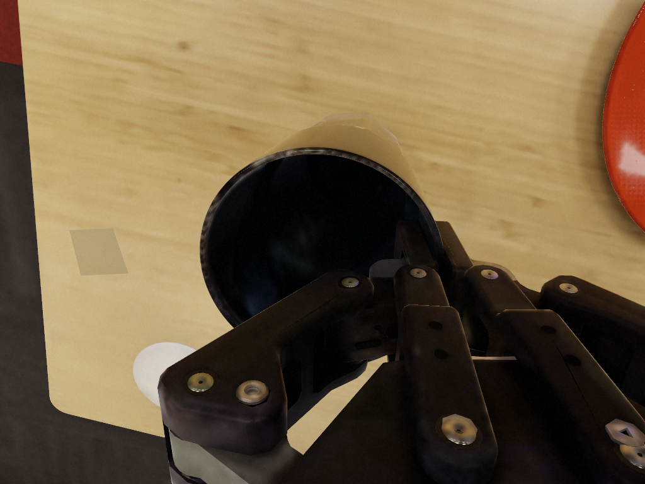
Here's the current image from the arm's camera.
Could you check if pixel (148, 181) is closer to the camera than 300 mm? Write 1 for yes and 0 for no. 0
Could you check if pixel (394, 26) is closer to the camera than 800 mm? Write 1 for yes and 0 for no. 1
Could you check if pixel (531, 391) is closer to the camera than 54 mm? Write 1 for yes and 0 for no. 0
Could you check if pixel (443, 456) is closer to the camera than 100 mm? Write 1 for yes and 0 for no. 1
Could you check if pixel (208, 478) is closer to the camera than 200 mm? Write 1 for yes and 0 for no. 1
